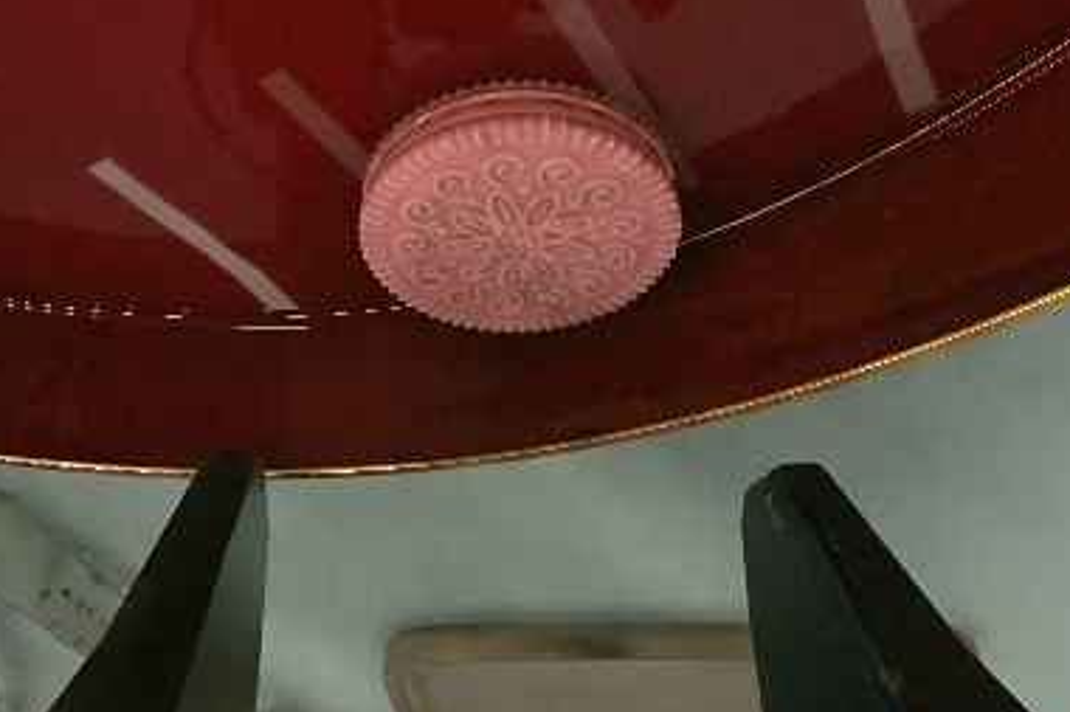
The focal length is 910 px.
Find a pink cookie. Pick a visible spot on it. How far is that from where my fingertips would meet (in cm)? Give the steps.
Where the fingertips would meet: at (503, 551), depth ≈ 10.4 cm
Pink cookie: at (446, 209), depth ≈ 12.2 cm
Forward = object depth - fingertip depth = 12.2 - 10.4 = 1.8 cm
Right of the fingertips ≈ -0.6 cm
Down from the fingertips ≈ -3.9 cm
Straight-line distance = sqrt(forward^2 + right^2 + down^2) = sqrt(1.8^2 + (-0.6)^2 + (-3.9)^2) = 4.3 cm
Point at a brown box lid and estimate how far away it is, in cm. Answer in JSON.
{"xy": [443, 674], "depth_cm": 33.2}
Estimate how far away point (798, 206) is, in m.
0.13
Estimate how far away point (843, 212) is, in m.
0.13
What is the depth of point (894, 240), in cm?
12.1
